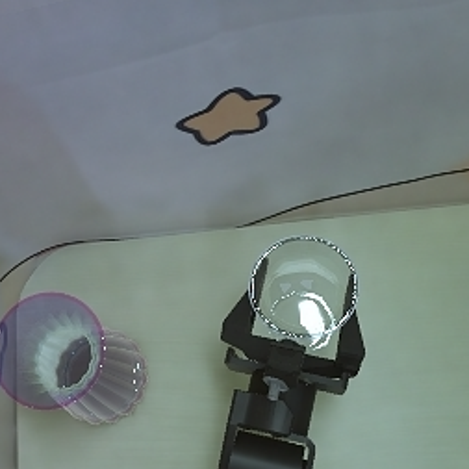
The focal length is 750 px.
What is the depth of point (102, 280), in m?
0.883
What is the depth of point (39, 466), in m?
0.852
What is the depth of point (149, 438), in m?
0.834
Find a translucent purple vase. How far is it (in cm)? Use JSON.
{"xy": [36, 364], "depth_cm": 70.8}
